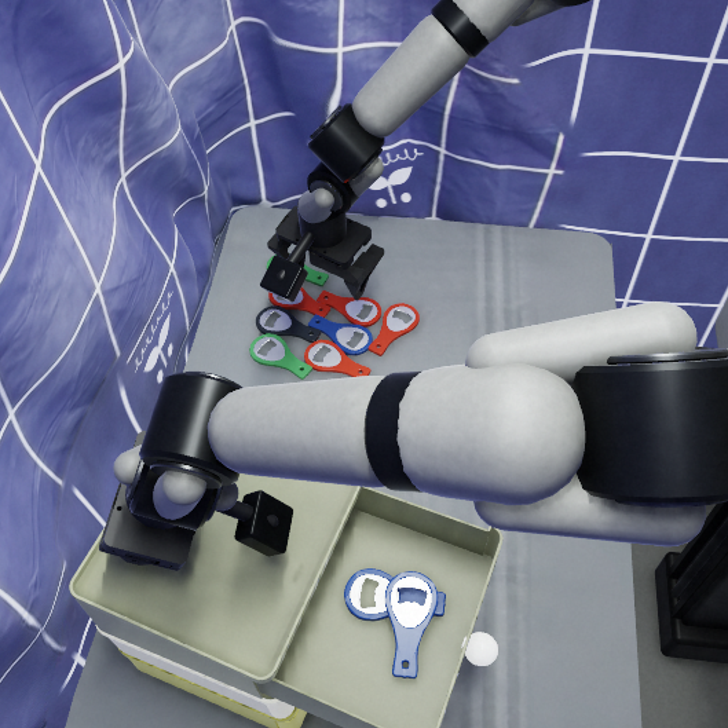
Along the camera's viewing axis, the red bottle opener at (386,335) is 1.135 metres out.
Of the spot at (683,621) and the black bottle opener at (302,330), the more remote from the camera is the spot at (683,621).
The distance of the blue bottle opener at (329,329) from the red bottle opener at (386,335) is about 0.078 metres.
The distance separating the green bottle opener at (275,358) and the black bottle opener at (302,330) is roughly 0.056 metres.
